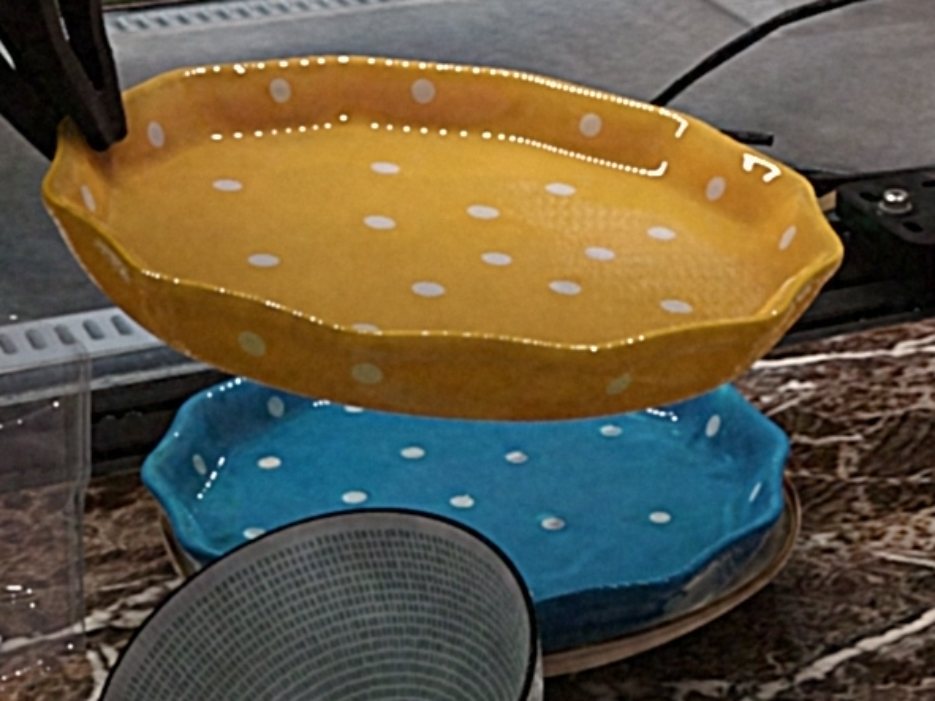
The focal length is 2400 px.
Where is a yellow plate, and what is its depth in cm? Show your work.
Pixel: (427, 261)
Edges: (44, 204), (828, 277)
Span in the image = sqrt((828 - 44)^2 + (277 - 204)^2) = 787 px
True span: about 18.4 cm
Distance = focal length * true span / span in the image = 2400 * 18.4 / 787 = 56.1 cm
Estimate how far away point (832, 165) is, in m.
1.090
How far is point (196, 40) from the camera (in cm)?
123.4
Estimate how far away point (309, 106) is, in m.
0.666
